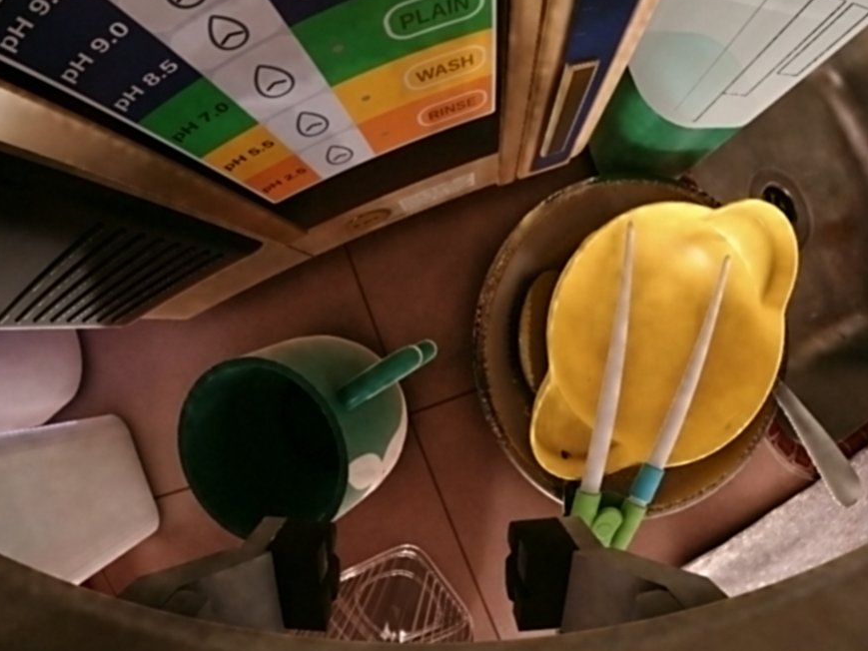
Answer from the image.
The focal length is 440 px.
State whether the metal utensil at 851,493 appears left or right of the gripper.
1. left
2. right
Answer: 2
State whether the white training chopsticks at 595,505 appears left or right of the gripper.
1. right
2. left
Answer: 1
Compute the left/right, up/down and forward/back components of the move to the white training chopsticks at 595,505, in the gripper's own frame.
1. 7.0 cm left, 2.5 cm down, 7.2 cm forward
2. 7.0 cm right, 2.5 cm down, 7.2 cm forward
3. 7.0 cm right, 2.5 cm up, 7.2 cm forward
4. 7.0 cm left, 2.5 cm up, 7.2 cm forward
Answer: 2
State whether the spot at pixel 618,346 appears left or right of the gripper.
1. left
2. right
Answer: 2
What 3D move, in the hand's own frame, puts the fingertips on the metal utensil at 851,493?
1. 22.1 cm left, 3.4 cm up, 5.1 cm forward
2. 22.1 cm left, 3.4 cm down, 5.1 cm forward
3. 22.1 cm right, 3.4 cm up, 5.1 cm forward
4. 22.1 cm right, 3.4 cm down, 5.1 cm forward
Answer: 4
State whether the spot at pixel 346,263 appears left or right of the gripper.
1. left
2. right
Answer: 1
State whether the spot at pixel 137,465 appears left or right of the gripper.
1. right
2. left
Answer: 2
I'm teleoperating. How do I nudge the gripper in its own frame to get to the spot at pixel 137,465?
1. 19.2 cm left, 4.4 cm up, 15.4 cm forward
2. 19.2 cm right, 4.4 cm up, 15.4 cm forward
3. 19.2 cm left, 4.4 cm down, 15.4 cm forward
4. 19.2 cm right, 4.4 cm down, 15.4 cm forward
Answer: 3
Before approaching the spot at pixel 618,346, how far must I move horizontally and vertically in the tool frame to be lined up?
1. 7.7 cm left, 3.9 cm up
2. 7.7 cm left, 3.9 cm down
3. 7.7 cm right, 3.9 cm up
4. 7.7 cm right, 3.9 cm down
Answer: 3
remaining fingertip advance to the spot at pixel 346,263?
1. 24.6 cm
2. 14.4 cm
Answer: 2
